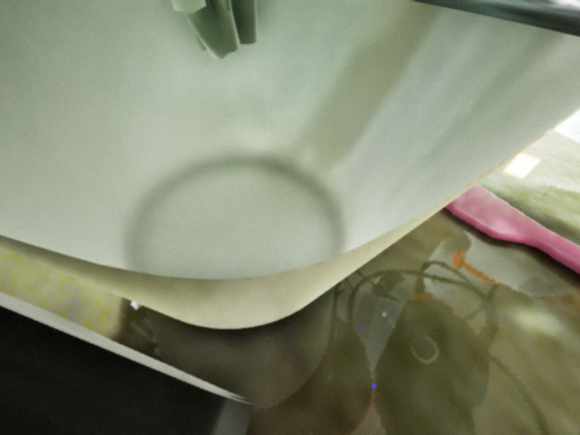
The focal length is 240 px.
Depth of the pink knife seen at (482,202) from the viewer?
~0.085 m

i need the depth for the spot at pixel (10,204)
~0.031 m

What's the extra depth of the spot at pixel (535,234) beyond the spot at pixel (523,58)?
~0.046 m

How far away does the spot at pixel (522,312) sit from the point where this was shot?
~0.063 m

